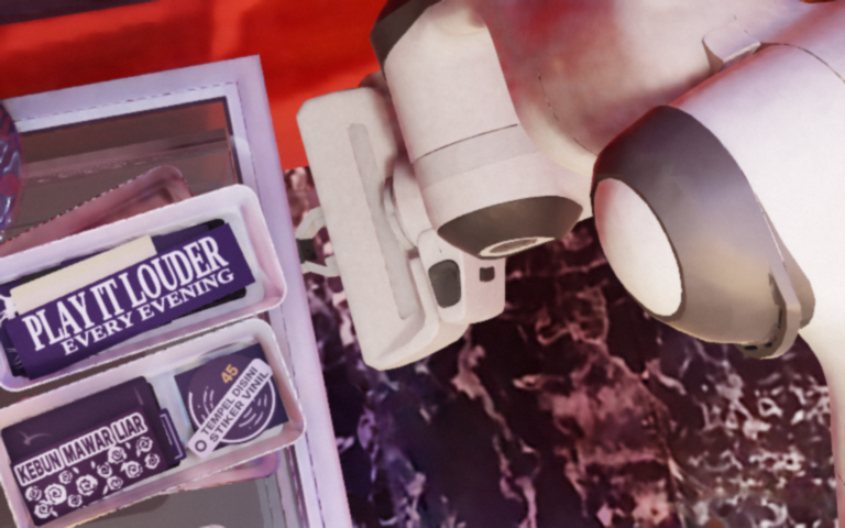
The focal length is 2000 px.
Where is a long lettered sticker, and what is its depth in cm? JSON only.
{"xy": [176, 279], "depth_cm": 132.6}
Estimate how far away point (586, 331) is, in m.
2.388
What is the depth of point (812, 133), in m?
0.857
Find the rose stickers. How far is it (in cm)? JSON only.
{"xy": [56, 492], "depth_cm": 129.7}
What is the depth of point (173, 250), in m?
1.328
